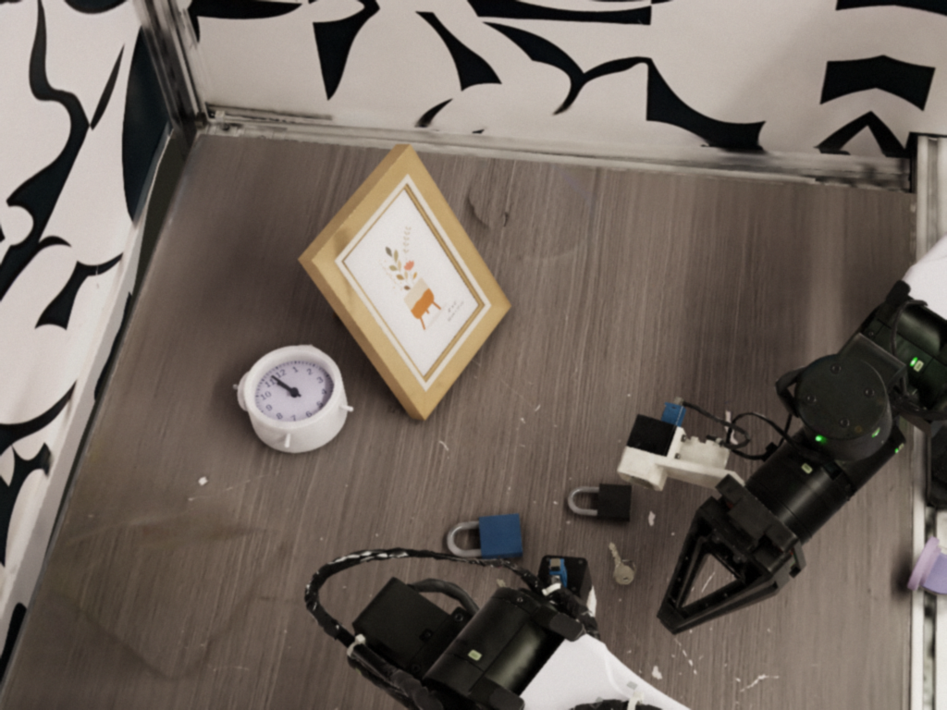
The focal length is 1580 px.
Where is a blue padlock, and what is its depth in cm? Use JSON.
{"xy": [500, 544], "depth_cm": 129.9}
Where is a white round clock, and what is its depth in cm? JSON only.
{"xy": [283, 397], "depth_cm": 137.3}
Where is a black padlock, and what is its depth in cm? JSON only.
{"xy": [611, 497], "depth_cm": 131.9}
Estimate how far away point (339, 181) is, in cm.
154.9
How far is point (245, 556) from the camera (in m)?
1.323
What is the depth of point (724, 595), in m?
1.053
